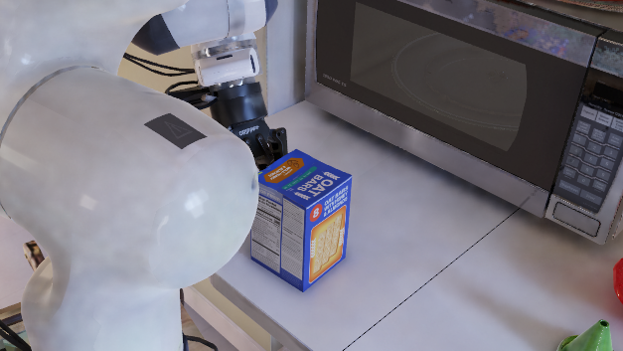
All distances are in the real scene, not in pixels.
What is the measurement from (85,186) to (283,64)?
86.9cm

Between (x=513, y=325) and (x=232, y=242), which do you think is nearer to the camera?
(x=232, y=242)

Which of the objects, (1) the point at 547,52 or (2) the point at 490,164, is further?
(2) the point at 490,164

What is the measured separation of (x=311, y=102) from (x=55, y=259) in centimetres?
85.2

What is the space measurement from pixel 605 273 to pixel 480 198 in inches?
8.30

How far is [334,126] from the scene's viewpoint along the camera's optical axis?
3.962 ft

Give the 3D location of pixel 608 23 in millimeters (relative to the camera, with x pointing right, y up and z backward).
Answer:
(360, 184, -840)

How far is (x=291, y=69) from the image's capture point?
1217 mm

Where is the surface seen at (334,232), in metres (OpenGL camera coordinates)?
(0.029, -0.072, -0.873)

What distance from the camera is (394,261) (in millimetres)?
930

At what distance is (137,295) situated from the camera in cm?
40.5

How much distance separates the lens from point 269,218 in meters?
0.854

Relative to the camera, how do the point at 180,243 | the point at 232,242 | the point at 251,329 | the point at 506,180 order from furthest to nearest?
the point at 251,329, the point at 506,180, the point at 232,242, the point at 180,243

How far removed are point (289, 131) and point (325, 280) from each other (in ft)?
1.208

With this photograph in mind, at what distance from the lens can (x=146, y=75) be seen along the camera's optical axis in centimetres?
149.7

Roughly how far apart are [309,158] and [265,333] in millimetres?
806

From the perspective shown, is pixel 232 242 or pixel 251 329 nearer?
pixel 232 242

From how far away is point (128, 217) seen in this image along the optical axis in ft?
1.141

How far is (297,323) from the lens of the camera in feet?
2.732

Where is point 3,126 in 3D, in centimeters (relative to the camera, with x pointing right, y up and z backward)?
(-17.1, 2.7, -38.0)

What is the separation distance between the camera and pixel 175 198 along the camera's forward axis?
0.346 meters

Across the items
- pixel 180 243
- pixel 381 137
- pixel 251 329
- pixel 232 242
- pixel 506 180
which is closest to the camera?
pixel 180 243

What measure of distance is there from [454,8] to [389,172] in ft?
0.935
